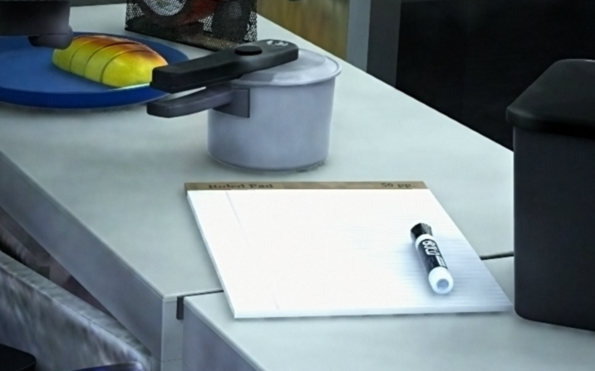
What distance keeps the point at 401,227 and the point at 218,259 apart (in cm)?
17.9

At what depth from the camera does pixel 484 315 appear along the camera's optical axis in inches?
62.83

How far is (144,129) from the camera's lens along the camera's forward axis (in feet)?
6.646

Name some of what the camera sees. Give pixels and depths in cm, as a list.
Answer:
- black wire mesh holder (224,2): 229.5 cm
- bin lid (586,106): 155.8 cm
- light grey pot (255,114): 188.8 cm
- marker (434,267): 162.6 cm
- pot lid (253,62): 188.1 cm

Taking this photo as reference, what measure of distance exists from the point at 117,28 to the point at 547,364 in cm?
102.3

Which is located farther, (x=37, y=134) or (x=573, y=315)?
(x=37, y=134)

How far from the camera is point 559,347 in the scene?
1542 mm

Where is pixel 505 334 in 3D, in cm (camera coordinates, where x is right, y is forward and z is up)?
(15.5, 156.0, -11.1)

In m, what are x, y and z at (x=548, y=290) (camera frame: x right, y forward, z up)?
(0.189, 1.572, -0.079)

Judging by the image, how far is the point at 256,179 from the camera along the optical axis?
6.200 feet

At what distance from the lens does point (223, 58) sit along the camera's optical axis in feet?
6.168

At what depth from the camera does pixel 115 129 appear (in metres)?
2.019

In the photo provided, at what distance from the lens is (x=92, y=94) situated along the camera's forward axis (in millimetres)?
2058

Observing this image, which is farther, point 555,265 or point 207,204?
point 207,204

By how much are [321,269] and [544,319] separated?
0.187 meters

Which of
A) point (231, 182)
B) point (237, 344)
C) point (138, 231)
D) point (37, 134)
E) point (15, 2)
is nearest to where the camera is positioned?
point (15, 2)

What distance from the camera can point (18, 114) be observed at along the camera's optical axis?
2.053 metres

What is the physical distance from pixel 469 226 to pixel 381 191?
0.100 meters
